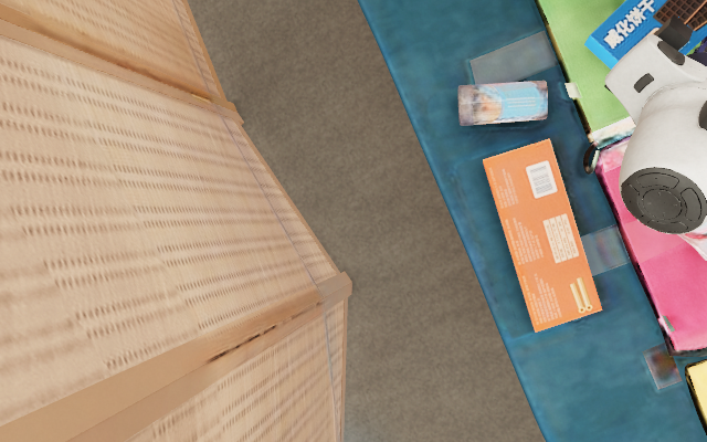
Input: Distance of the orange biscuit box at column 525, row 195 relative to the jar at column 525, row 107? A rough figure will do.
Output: 4 inches
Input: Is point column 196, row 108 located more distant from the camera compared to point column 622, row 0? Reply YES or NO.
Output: YES
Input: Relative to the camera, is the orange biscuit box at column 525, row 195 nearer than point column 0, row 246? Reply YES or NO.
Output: NO
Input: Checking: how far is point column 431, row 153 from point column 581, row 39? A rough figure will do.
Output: Approximately 10 inches.
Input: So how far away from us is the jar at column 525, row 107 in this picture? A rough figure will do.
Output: Looks like 32 inches.
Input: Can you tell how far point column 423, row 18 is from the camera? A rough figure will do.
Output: About 35 inches from the camera.
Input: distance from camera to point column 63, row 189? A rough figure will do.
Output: It's roughly 30 inches from the lens.
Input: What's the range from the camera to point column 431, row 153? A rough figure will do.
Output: Depth: 35 inches.
